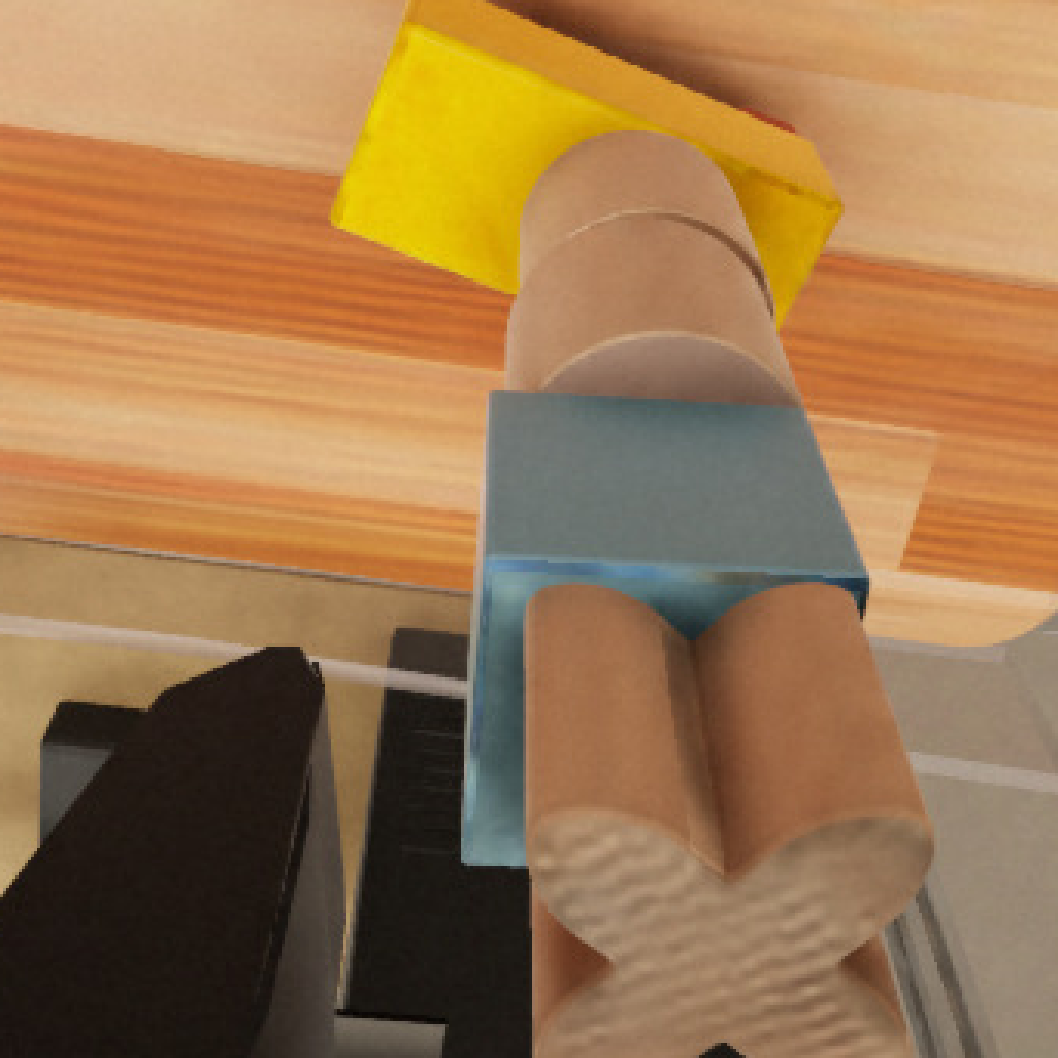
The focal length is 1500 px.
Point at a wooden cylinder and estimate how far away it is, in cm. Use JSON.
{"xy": [682, 335], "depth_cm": 13.3}
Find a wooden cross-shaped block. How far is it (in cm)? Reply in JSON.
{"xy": [734, 880], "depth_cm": 9.1}
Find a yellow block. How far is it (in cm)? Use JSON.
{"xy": [453, 156], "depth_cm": 18.7}
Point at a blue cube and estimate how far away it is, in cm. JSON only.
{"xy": [719, 511], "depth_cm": 11.8}
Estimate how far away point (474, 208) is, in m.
0.191
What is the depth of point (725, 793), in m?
0.097
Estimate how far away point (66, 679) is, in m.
0.746
